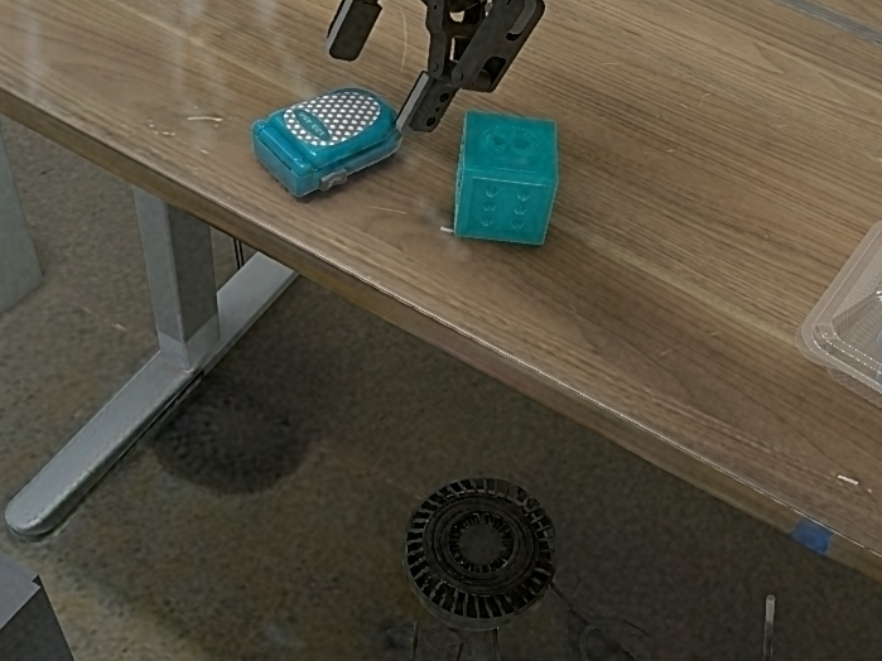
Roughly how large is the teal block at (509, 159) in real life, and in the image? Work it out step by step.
Physical size: about 7.5 cm
Edge pixels: (499, 240), (515, 116)
Size in pixels = sqrt((515 - 499)^2 + (240 - 116)^2) = 125 px
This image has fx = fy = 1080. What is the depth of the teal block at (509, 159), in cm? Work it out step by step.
Depth = focal length * physical size / size in pixels = 1080 * 7.5 / 125 = 64.8 cm
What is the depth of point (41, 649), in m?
0.519
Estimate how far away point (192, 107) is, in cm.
68.5
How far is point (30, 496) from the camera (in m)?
1.408
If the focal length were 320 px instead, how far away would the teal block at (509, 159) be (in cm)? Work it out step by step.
Depth = focal length * physical size / size in pixels = 320 * 7.5 / 125 = 19.2 cm
